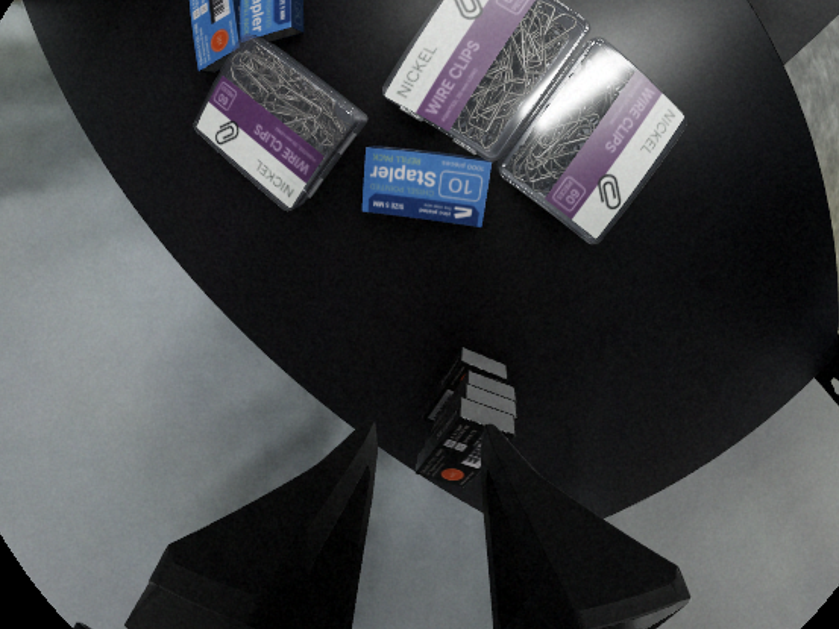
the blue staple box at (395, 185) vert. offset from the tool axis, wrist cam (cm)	up by 7.2
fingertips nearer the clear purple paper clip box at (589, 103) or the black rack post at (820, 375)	clear purple paper clip box
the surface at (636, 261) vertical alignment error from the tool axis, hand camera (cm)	up by 4.0
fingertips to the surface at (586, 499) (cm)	right by 13.1, down by 17.9, forward by 8.5
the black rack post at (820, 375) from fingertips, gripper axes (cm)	right by 35.3, down by 5.8, forward by 5.5
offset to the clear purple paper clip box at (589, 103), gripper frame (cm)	right by 5.6, up by 10.6, forward by 3.9
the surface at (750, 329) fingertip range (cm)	21.4
